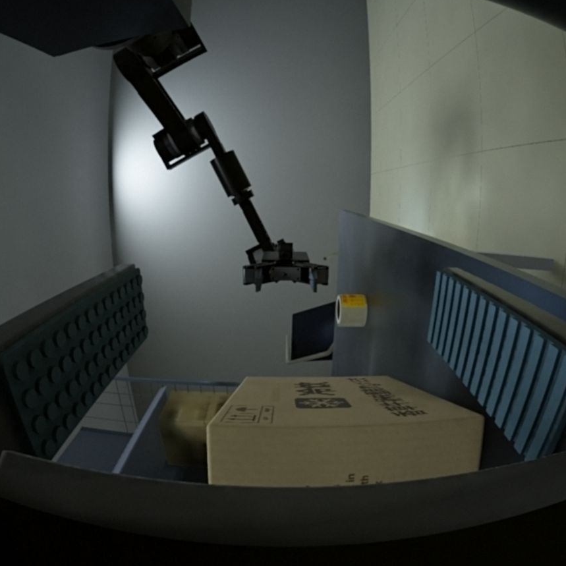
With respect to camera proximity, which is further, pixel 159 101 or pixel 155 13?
pixel 159 101

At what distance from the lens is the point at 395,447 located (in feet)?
0.765

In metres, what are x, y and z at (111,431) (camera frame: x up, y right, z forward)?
(-0.656, -0.775, 1.367)

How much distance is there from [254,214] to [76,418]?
0.835 m

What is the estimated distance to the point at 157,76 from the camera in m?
0.653

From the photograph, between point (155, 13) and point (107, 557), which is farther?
point (155, 13)

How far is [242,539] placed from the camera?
0.060 feet

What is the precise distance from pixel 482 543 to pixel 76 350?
0.228 ft

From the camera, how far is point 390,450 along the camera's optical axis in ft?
0.764

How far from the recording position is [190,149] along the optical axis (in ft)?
2.691

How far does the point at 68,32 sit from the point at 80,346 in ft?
1.676

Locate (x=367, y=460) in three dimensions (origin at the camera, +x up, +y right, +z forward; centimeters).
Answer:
(-12.9, 6.3, 23.2)

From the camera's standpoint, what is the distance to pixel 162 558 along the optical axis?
0.015m

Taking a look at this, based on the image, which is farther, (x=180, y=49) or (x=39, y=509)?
(x=180, y=49)

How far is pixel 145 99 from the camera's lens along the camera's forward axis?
68.1cm

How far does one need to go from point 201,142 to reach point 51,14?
548 millimetres

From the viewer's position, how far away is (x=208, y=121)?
2.625ft
